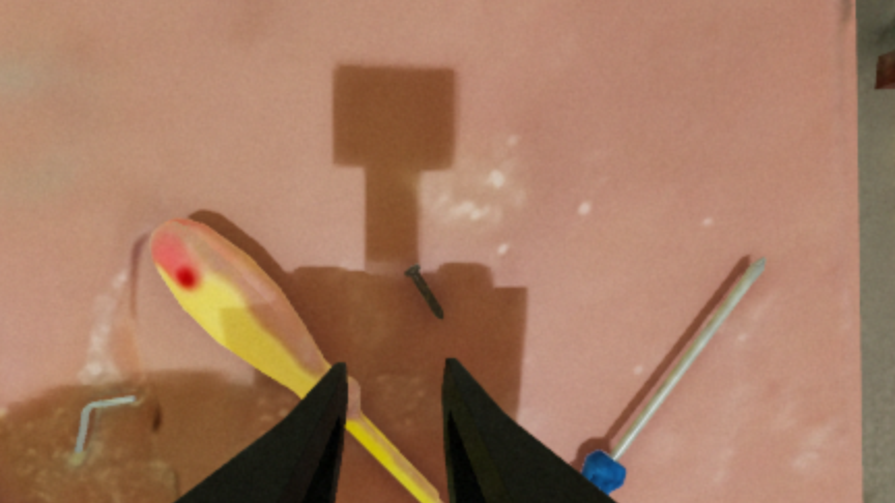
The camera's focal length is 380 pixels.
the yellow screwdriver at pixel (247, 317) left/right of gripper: left
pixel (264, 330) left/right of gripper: left
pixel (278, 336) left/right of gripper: left
